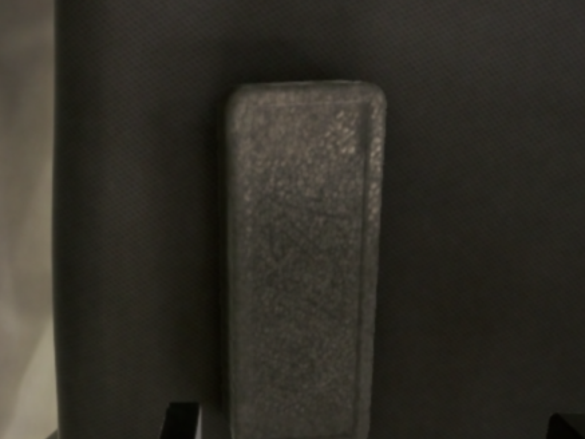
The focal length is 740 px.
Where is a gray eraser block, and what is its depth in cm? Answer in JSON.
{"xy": [281, 387], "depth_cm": 25.7}
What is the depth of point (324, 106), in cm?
22.8
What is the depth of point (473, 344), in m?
0.287
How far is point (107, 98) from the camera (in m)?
0.249
